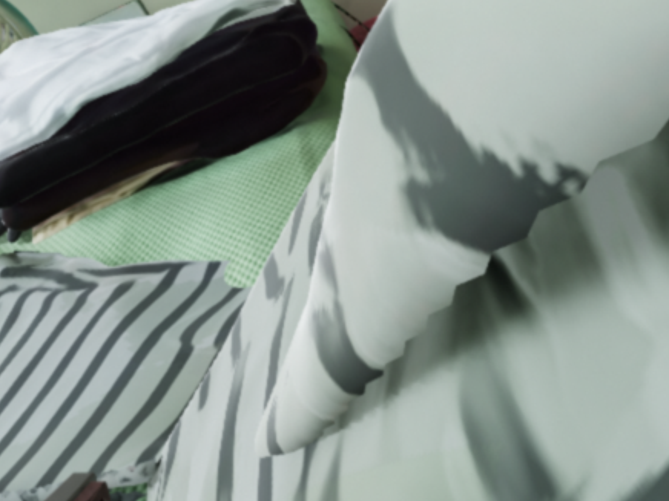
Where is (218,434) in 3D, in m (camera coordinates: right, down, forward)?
(-0.041, 0.065, 0.224)

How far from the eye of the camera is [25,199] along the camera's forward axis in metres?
0.599

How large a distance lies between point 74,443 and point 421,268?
302 millimetres

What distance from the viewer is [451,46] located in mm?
72

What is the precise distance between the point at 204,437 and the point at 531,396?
0.592ft

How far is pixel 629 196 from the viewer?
7.9 centimetres

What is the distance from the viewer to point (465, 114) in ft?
0.225

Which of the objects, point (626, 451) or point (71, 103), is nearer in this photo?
point (626, 451)

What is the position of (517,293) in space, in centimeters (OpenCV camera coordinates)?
(2.8, 0.6, 9.4)

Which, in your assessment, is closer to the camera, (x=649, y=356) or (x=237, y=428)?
(x=649, y=356)

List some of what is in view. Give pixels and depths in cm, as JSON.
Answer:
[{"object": "white folded garment", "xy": [2, 117], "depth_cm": 58.5}]

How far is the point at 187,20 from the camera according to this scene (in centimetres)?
53.5

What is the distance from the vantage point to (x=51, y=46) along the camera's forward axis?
713mm

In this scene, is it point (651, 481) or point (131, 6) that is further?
point (131, 6)

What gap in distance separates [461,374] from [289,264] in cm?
12.5

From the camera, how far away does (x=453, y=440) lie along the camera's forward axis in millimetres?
99

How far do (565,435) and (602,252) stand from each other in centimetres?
2.4

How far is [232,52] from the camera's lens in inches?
21.83
